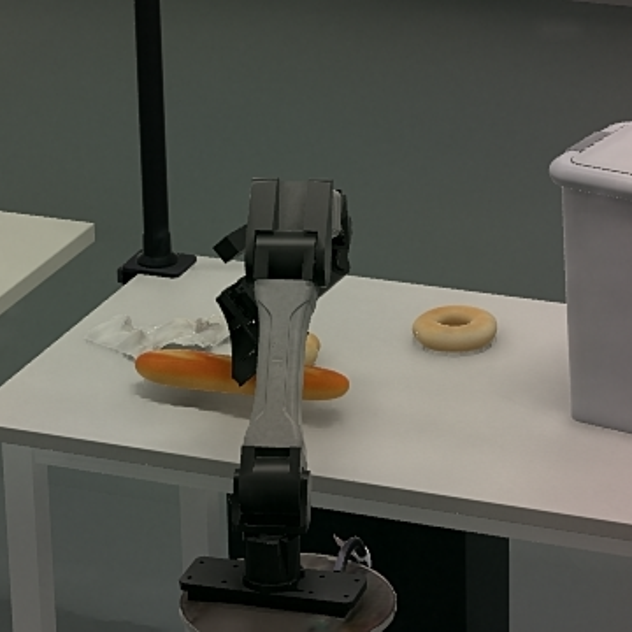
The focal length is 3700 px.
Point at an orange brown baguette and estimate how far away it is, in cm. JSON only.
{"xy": [174, 360], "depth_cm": 451.1}
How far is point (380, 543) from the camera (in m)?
5.001
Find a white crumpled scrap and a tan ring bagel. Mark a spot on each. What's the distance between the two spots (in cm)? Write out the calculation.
White crumpled scrap: pixel (127, 341), depth ~ 469.5 cm
Tan ring bagel: pixel (429, 325), depth ~ 466.0 cm
Difference across the image ~ 38.2 cm
Depth difference = 469.5 - 466.0 = 3.5 cm
Straight-line distance = sqrt(difference across the image**2 + depth difference**2) = sqrt(38.2**2 + 3.5**2) = 38.4 cm
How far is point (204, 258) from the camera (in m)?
4.980
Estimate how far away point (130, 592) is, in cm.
574.2
